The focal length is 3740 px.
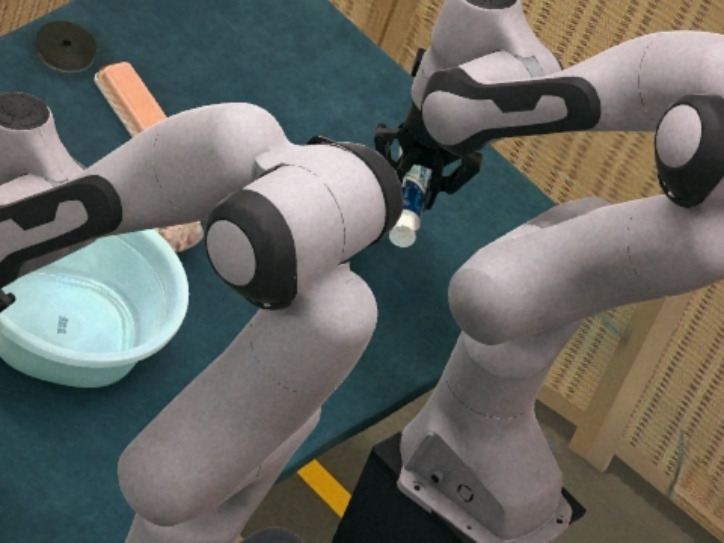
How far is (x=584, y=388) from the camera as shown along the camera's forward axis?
5.497 metres

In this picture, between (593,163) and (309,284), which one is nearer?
(309,284)

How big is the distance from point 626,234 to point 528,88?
0.216 metres

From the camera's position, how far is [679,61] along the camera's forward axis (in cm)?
400.5

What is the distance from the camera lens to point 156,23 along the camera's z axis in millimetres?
4807

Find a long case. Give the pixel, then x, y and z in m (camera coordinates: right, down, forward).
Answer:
(130, 100), at (-0.288, -0.213, 4.658)

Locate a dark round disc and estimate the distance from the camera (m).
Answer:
[65,49], 4.702 m

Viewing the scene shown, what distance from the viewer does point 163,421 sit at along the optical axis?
149.70 inches

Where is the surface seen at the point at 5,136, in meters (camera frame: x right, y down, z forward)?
(-0.373, -0.141, 3.906)

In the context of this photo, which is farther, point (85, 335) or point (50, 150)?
point (85, 335)

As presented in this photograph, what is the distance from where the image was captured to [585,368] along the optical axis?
5475mm

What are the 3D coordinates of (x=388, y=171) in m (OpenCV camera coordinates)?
(0.026, -0.099, 3.680)

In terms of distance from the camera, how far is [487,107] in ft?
13.639

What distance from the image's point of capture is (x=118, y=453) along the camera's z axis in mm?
4286

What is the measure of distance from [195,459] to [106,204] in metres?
0.274

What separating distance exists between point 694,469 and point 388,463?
45.35 inches

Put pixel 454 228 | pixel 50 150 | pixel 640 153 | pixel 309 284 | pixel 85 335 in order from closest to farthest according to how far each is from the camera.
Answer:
pixel 309 284, pixel 50 150, pixel 85 335, pixel 454 228, pixel 640 153

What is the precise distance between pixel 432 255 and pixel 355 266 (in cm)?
10.9

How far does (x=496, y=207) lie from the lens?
475.0cm
